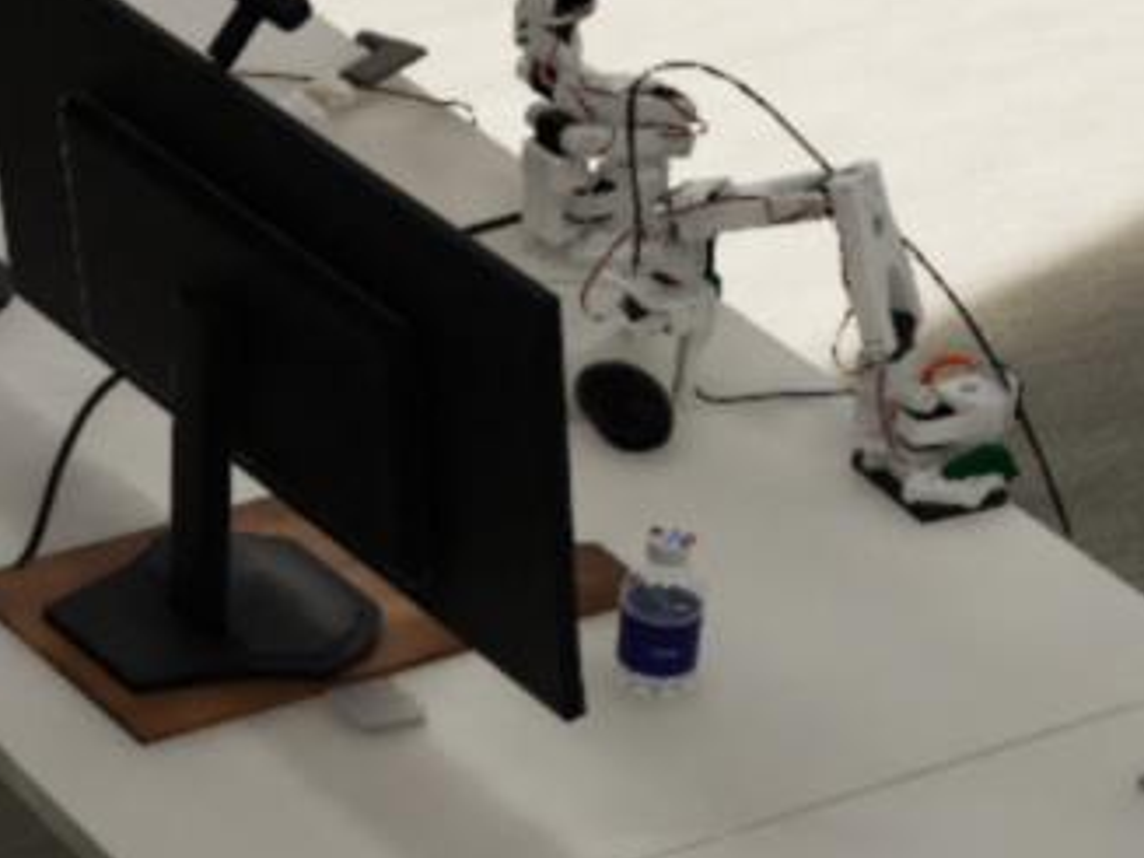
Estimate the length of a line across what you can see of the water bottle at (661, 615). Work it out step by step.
True span ~ 9.9 cm
Edges: (651, 699), (667, 567)
Span in pixels = sqrt((667 - 651)**2 + (699 - 567)**2) = 133 px
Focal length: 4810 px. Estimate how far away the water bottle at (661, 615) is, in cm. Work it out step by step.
Distance = focal length * true span / span in pixels = 4810 * 9.9 / 133 = 358.0 cm
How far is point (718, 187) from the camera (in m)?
3.708
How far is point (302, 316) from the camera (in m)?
3.232
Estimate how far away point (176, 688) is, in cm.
338.0
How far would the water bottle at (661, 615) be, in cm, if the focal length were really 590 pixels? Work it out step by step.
Distance = focal length * true span / span in pixels = 590 * 9.9 / 133 = 43.9 cm
